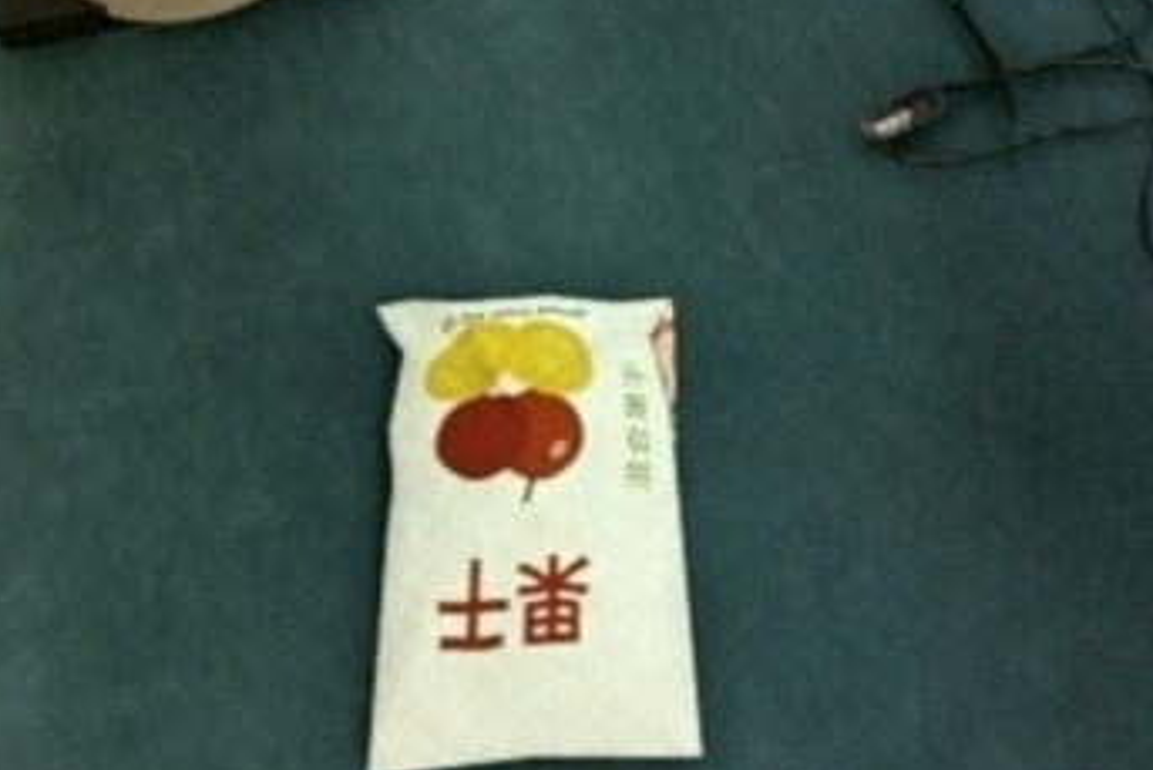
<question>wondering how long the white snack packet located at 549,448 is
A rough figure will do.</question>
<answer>16 centimetres</answer>
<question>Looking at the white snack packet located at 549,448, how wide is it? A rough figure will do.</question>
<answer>10 centimetres</answer>
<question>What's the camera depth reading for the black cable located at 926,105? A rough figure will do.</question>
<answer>61 centimetres</answer>
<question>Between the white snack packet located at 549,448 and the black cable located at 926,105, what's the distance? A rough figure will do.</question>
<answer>21 centimetres</answer>
